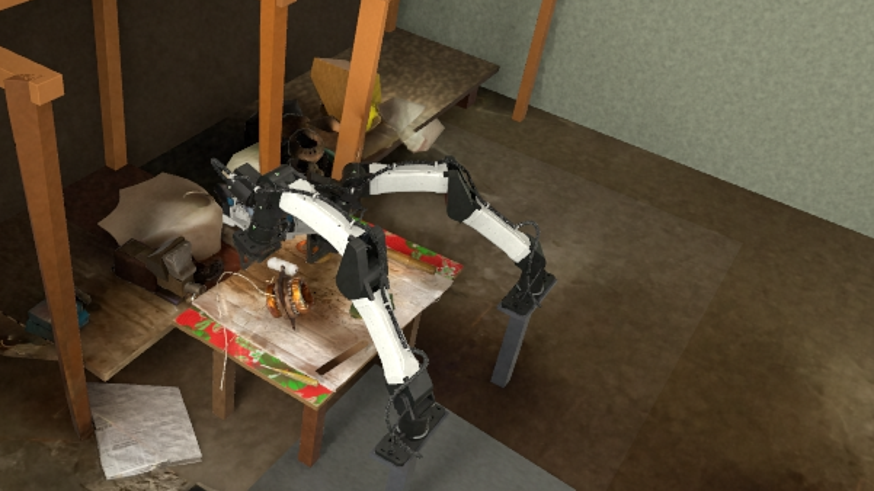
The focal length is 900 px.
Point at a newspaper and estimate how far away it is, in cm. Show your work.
Location: (125, 421)
Opposite edges: (96, 431), (187, 413)
Span in the image = sqrt((187 - 96)**2 + (431 - 413)**2) = 93 px
Actual span ~ 22.9 cm
Distance from the camera = focal length * actual span / span in the image = 900 * 22.9 / 93 = 221.6 cm
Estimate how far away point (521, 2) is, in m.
3.627
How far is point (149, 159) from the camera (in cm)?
287.2
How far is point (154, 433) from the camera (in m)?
2.253
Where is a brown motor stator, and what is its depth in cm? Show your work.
Location: (281, 298)
Opposite edges: (274, 318), (302, 277)
Span in the image = sqrt((302 - 274)**2 + (318 - 277)**2) = 50 px
Actual span ~ 11.5 cm
Distance from the camera = focal length * actual span / span in the image = 900 * 11.5 / 50 = 207.0 cm
